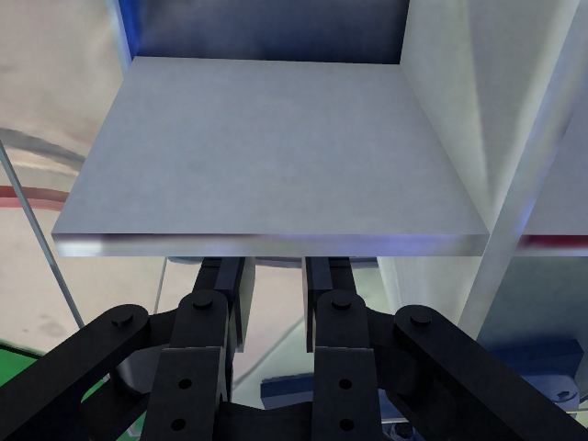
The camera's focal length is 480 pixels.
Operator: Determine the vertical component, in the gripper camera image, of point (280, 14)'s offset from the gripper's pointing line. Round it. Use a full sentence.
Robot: To bring the jaws onto point (280, 14) vertically in the wrist view, the gripper should travel 7 cm up.
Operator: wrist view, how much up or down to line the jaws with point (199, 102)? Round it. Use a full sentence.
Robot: In the gripper's frame, point (199, 102) sits relative to its pointing line, up or down, at 5 cm up.
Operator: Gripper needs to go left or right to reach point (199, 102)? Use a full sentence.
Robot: Measured against the claw, point (199, 102) lies left.
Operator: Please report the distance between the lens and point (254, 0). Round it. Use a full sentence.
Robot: The image puts point (254, 0) at a depth of 15 cm.
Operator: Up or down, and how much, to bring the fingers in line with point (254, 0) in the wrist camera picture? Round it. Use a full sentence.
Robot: In the wrist view, the vertical jog that puts the tool tip in line with point (254, 0) is 8 cm up.
